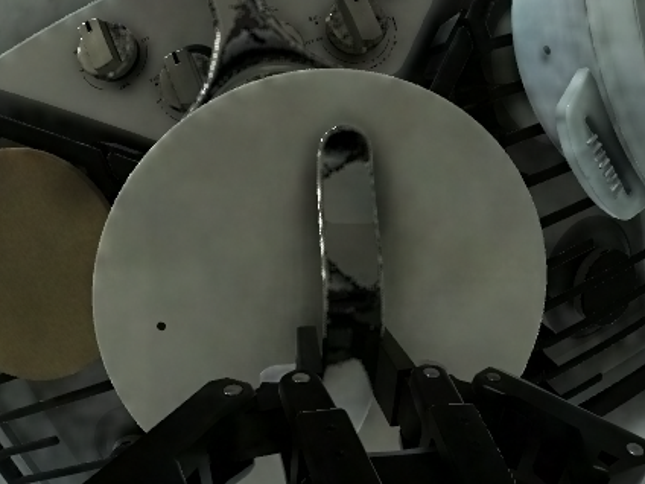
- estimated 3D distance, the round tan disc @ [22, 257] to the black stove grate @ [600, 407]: 53 centimetres.
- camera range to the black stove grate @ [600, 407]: 39 centimetres.
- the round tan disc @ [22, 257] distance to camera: 27 centimetres.
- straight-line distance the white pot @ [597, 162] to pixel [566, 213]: 13 centimetres.
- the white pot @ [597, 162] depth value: 21 centimetres.
